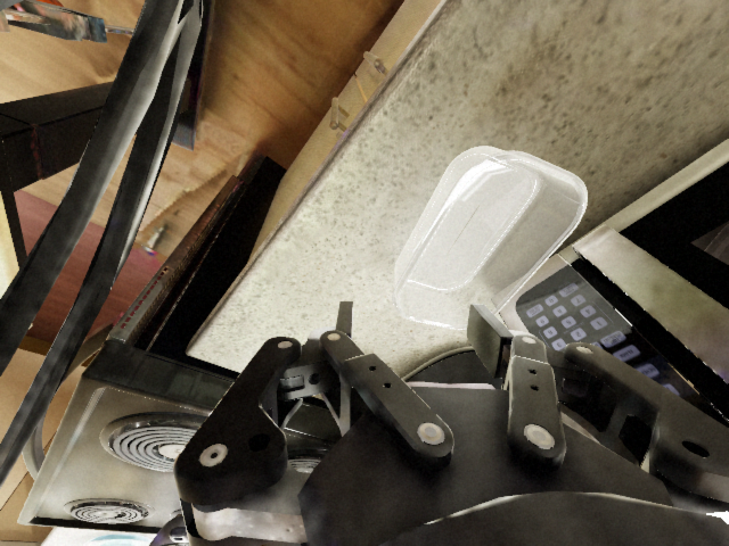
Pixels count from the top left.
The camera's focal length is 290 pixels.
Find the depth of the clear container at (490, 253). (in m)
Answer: 0.360 m
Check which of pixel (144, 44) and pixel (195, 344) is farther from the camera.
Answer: pixel (195, 344)
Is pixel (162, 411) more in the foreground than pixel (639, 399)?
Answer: nope
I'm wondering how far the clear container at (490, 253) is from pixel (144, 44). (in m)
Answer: 0.371 m
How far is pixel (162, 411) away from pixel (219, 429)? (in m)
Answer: 0.480 m
